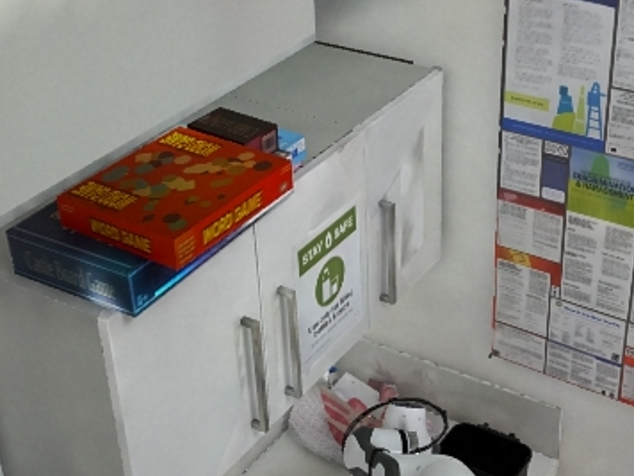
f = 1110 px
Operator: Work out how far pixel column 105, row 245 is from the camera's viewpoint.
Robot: 1.60 metres
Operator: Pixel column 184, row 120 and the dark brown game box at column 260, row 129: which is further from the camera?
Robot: pixel column 184, row 120
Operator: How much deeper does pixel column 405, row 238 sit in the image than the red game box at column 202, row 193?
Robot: 0.71 metres
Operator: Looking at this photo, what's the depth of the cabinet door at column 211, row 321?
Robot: 1.80 metres
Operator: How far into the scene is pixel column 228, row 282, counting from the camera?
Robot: 1.81 metres
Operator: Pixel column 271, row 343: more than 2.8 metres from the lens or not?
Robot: nope
